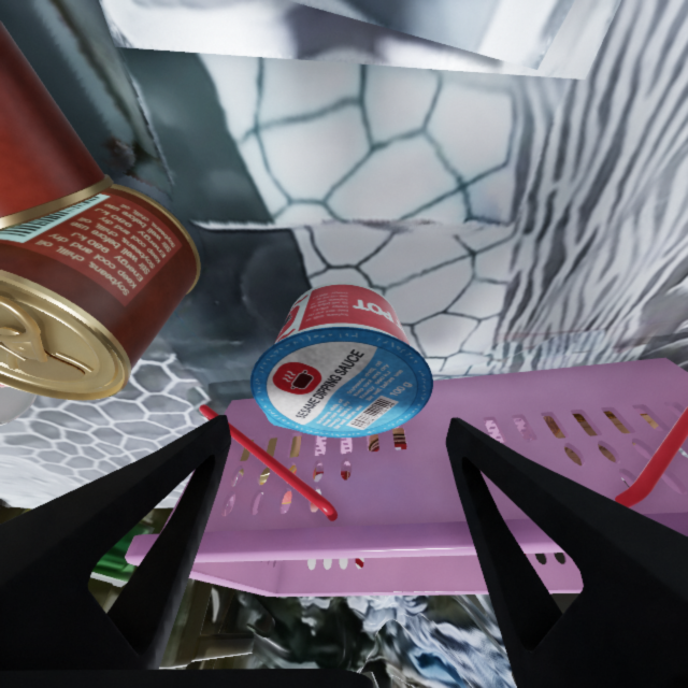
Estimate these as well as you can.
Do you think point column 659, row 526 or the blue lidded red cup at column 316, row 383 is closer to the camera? point column 659, row 526
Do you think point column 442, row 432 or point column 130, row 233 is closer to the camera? point column 130, row 233
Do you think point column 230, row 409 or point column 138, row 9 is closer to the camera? point column 138, row 9
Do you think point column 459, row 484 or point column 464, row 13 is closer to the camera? point column 464, row 13
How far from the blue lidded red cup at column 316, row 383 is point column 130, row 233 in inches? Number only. 3.4
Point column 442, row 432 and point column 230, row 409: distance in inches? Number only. 5.8
